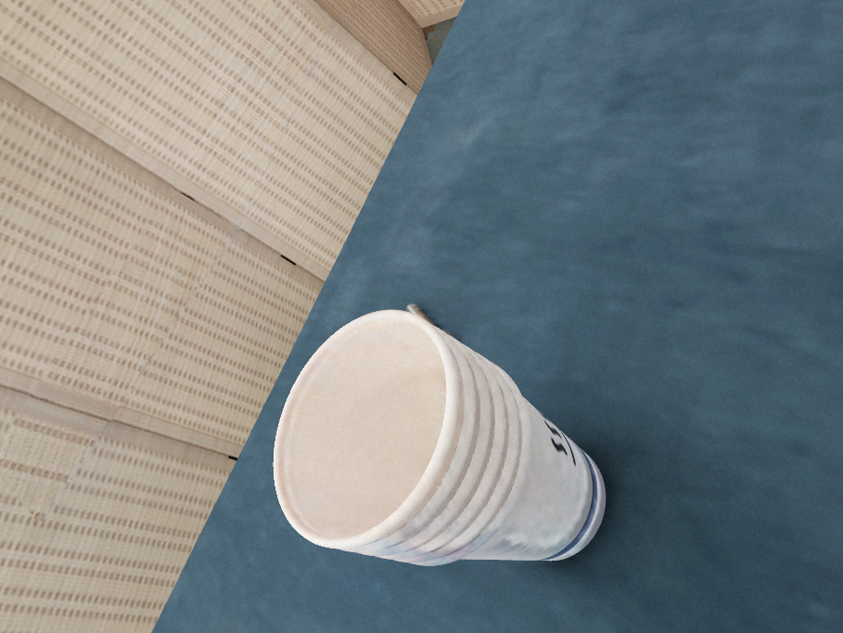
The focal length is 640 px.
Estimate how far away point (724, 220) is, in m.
0.289
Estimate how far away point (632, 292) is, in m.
0.303
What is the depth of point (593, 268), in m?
0.322
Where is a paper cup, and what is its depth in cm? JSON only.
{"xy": [332, 486], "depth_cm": 22.1}
